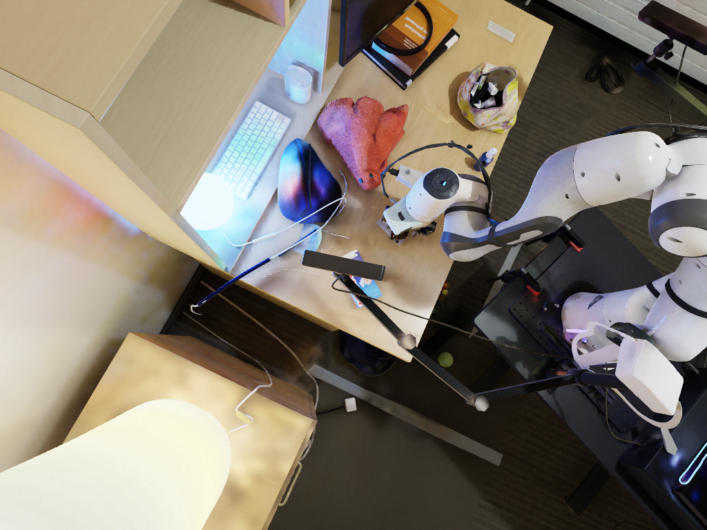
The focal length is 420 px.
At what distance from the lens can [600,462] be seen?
112.2 centimetres

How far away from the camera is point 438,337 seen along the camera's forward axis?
191.0 cm

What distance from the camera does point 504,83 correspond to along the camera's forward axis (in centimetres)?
132.2

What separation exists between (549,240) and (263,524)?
3.695 feet

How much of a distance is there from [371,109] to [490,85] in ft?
1.28

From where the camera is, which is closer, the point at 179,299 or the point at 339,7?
the point at 339,7

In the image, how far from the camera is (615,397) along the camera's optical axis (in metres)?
1.11

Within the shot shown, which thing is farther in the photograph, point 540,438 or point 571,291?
point 540,438

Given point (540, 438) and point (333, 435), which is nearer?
point (333, 435)

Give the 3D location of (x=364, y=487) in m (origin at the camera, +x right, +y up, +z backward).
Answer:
(0.048, -0.940, -1.763)

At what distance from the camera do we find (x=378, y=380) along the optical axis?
1852 millimetres

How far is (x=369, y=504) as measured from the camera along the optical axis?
69.00 inches

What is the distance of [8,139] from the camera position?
0.61 m

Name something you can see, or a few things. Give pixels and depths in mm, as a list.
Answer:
- white keyboard (246,156): 1164 mm
- blue pouch (307,172): 1138 mm
- orange book (440,13): 1281 mm
- monitor (355,23): 1006 mm
- patterned bag (504,108): 1230 mm
- long thin dark cylinder (241,276): 1100 mm

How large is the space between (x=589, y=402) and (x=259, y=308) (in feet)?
4.21

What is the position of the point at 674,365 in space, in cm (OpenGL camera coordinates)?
(90.9, -28.4, -118.0)

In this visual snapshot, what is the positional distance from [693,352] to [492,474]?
130.1 cm

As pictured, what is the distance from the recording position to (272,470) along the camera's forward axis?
3.572 ft
